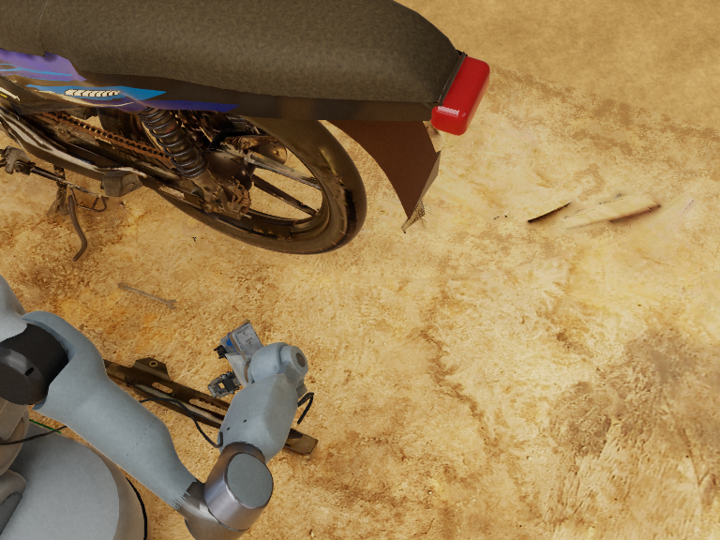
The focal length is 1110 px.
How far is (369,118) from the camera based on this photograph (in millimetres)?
1708

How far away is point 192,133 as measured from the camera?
2.16m

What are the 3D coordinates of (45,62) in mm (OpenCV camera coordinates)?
(-528, -349, 1865)

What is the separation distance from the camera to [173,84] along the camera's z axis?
176.3 centimetres

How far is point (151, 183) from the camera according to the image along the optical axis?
2197 mm

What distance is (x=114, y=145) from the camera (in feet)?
7.47

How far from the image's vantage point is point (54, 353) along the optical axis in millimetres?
1543

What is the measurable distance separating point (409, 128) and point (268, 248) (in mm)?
613

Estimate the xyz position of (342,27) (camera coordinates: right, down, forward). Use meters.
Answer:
(-0.026, -0.361, 1.655)

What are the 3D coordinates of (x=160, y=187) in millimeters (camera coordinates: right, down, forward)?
(-393, -164, 2193)

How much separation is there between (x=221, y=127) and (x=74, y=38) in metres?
0.49

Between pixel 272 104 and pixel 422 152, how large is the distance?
32.3 centimetres

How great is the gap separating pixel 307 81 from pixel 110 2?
0.36 metres

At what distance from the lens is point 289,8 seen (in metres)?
1.68

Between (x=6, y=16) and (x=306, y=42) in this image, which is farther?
(x=6, y=16)

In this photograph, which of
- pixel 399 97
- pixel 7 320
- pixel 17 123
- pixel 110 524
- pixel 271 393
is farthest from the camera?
pixel 17 123

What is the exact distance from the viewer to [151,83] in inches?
69.94

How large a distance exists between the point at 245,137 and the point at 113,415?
72.4cm

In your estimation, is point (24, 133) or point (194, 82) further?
point (24, 133)

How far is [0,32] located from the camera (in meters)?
1.89

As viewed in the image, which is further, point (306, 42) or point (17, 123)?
point (17, 123)

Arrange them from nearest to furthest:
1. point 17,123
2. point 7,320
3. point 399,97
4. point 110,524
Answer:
1. point 7,320
2. point 399,97
3. point 110,524
4. point 17,123

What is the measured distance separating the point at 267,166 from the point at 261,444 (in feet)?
2.12
